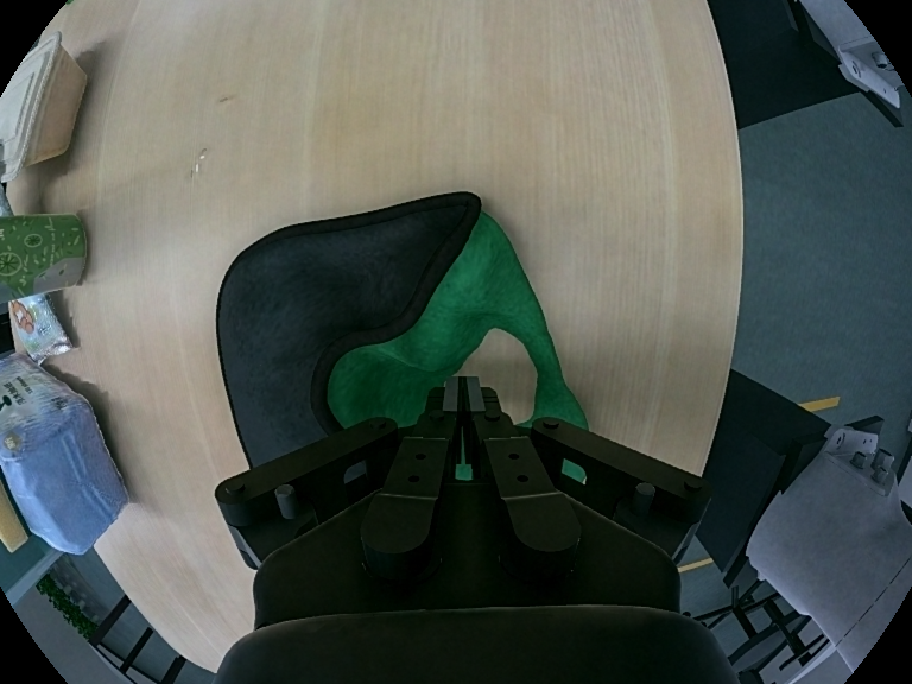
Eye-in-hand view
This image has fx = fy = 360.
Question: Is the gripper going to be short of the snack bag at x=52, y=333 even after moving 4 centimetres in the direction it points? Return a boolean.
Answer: False

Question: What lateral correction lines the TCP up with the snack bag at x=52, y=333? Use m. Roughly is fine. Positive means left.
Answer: +0.34

